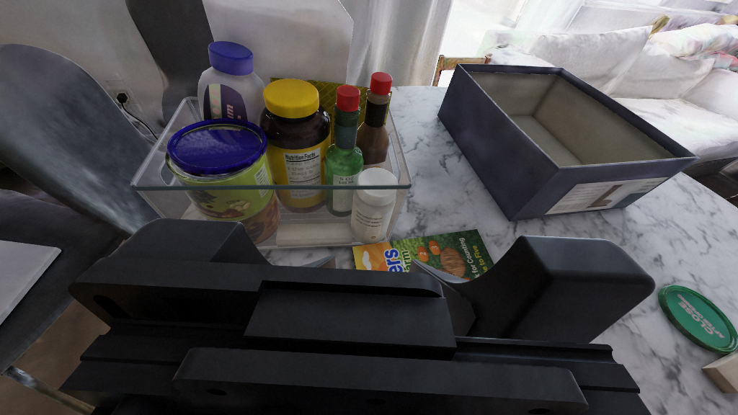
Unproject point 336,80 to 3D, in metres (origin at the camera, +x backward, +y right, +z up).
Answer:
(-0.296, -0.038, 0.151)

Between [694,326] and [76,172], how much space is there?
3.389 ft

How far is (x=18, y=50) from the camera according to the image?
1.541 ft

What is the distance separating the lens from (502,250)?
0.372 meters

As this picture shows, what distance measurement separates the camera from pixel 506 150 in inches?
15.55

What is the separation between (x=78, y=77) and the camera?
0.579 meters

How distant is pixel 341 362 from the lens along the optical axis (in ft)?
0.100

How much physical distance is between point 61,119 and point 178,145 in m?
0.545

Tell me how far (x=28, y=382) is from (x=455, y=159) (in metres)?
0.928

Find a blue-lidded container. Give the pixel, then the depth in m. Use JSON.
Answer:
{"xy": [210, 149], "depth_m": 0.240}

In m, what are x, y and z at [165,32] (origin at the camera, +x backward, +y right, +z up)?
(-0.968, -0.788, 0.679)

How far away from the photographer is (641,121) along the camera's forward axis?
437mm

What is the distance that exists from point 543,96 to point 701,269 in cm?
43.1

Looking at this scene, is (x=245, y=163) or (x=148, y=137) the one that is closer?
(x=245, y=163)

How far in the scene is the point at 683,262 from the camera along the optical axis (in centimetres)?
40.2

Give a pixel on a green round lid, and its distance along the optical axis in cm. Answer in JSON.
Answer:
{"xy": [715, 325], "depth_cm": 33.5}

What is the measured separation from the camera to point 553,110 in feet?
1.910

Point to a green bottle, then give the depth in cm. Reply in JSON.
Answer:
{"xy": [341, 158], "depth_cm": 28.6}

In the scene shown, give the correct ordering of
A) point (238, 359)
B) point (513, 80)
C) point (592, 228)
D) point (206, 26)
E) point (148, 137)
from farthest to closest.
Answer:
point (148, 137) > point (206, 26) > point (513, 80) > point (592, 228) > point (238, 359)

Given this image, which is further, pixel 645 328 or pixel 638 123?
pixel 638 123

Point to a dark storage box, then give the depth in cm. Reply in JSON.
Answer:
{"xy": [509, 133], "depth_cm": 38.4}
